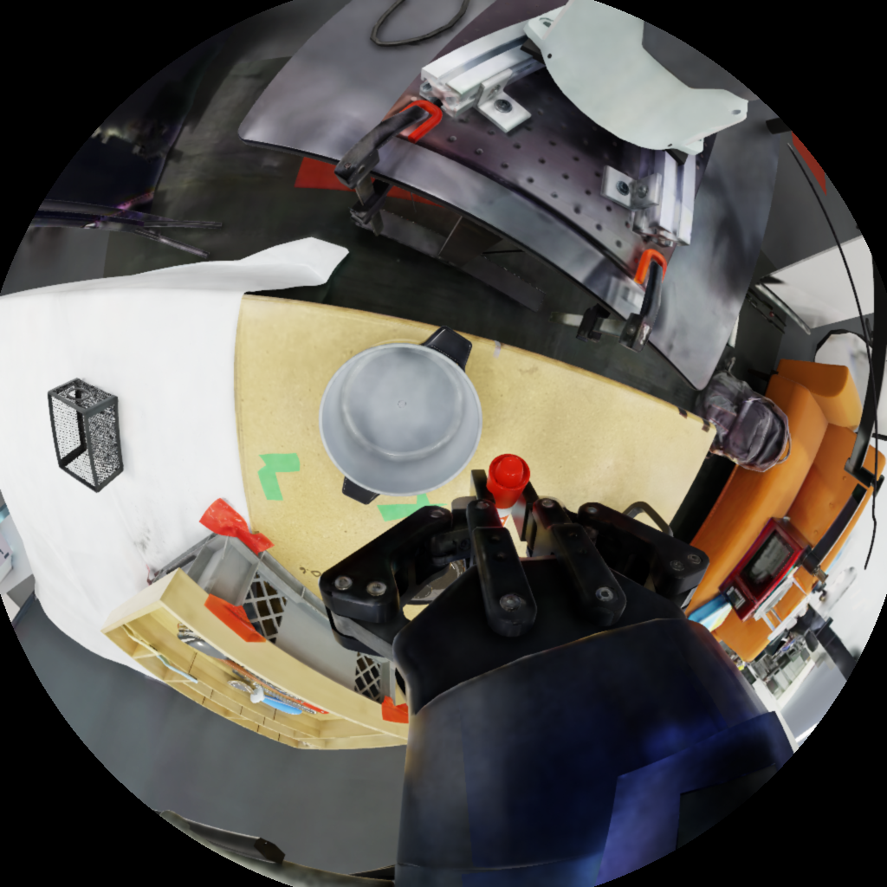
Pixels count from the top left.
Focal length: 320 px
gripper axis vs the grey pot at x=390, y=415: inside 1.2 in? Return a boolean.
False
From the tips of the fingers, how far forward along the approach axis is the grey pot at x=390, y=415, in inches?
About 5.1 in, forward only.
